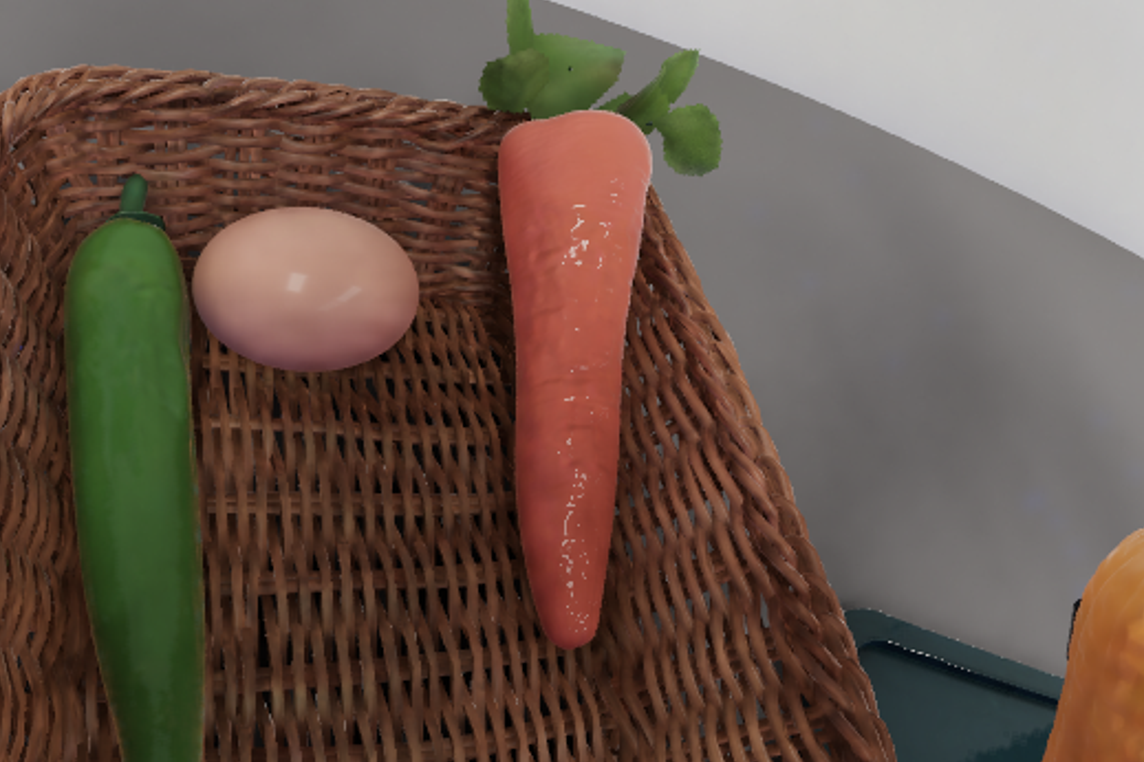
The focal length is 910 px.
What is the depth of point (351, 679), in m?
0.191
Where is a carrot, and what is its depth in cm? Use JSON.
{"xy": [600, 181], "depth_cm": 22.7}
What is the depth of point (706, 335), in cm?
22.9
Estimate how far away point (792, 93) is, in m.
0.480
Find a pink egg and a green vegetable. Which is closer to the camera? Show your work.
Pink egg: at (294, 263), depth: about 21.8 cm
Green vegetable: at (115, 472), depth: about 18.3 cm
Compare the depths: 18.3 < 21.8
Answer: green vegetable
